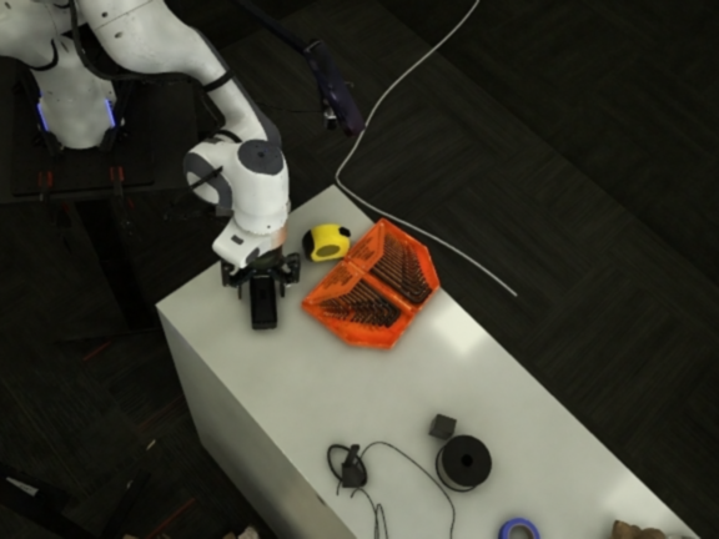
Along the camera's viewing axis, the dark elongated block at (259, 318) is 1.22 m out.
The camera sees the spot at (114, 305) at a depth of 2.35 m.
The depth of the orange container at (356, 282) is 1.29 m.
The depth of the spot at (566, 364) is 2.47 m.
